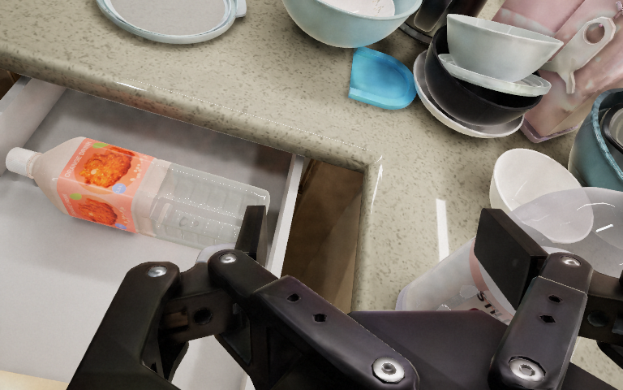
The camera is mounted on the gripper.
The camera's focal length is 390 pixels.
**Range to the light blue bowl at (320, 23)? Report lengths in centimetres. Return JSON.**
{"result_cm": 51.3}

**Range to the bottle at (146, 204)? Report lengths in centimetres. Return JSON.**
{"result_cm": 43.8}

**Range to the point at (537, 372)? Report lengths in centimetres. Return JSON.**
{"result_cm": 7.1}

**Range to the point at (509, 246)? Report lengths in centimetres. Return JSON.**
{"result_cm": 13.5}

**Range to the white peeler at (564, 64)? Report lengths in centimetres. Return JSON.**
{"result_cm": 53.7}

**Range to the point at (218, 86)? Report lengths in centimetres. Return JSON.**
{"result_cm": 49.5}

